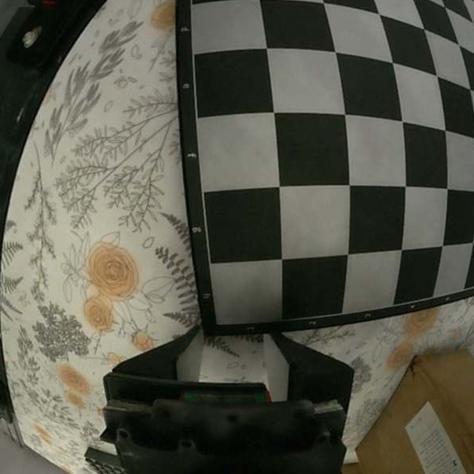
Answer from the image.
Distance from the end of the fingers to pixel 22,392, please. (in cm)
33.3cm.
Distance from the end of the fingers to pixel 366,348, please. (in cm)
10.4cm.
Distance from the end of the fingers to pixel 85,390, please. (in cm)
17.5cm.
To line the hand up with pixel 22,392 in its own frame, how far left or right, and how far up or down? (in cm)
29.9cm left, then 13.4cm down.
